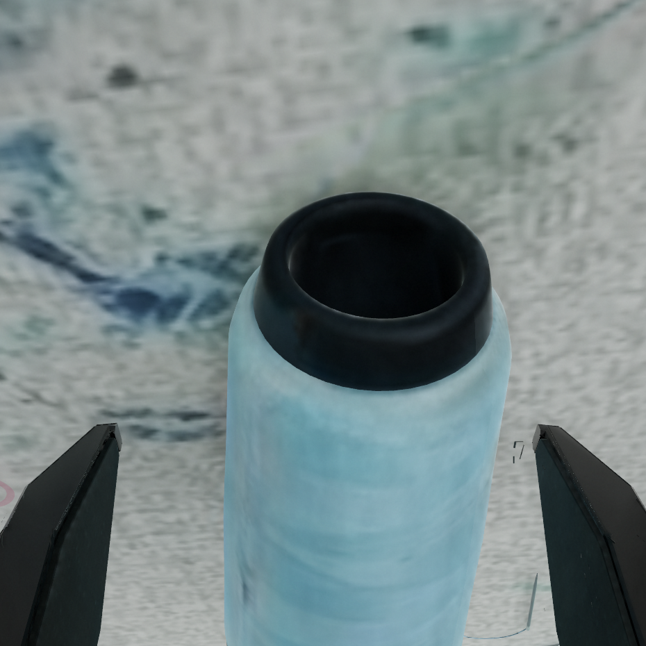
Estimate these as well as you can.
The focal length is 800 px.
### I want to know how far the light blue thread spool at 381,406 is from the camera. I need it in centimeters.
9.5 cm

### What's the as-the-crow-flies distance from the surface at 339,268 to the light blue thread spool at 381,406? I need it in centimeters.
2.8 cm

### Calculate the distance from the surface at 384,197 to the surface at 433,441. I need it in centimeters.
3.3 cm

